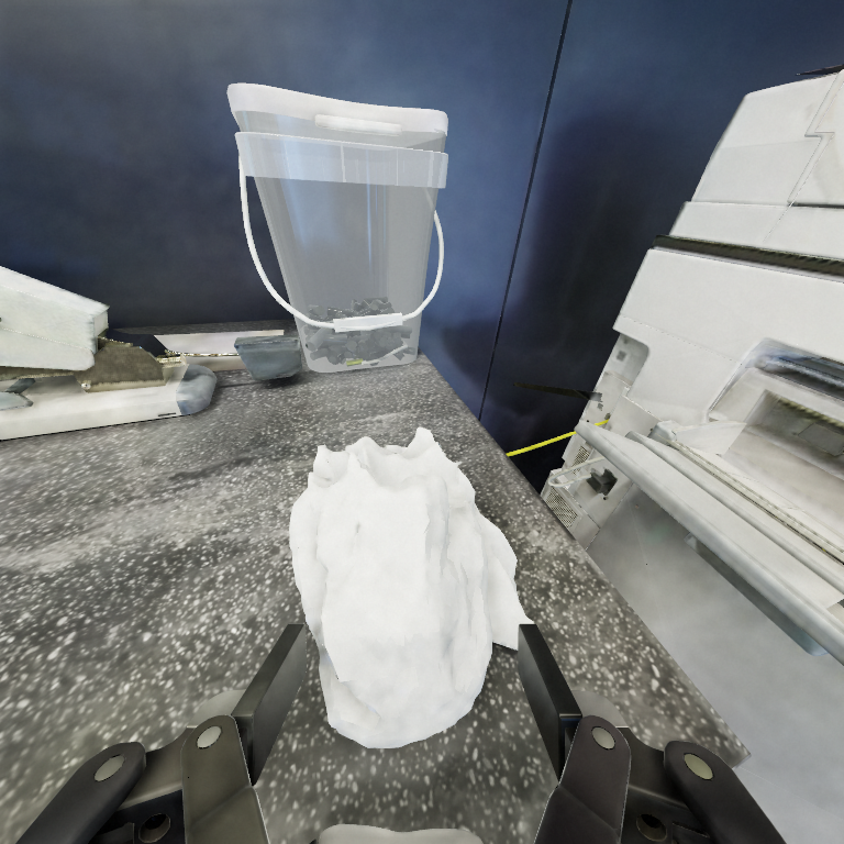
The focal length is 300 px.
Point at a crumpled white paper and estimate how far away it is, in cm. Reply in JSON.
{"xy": [446, 581], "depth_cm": 12.4}
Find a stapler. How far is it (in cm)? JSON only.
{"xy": [53, 320], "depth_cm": 24.6}
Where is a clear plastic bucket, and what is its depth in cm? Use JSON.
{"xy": [328, 198], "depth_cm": 26.9}
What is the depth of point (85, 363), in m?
0.270
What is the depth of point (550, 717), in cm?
9.1
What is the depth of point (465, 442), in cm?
29.8
